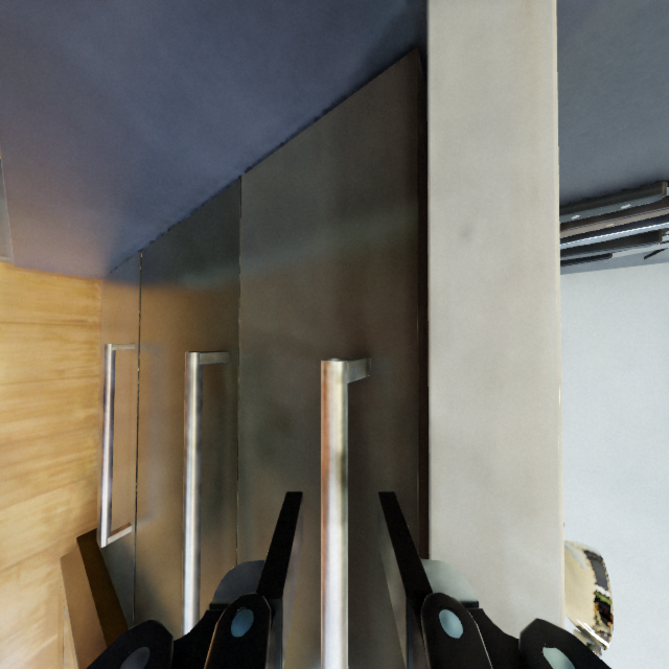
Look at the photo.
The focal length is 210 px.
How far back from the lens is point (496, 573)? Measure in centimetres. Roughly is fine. Roughly 8 cm.
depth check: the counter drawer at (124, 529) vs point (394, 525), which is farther The counter drawer at (124, 529).
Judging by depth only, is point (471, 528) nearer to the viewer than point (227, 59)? Yes.
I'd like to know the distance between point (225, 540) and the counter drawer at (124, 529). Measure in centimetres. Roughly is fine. Roughly 33 cm.
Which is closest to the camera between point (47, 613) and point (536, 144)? Point (536, 144).
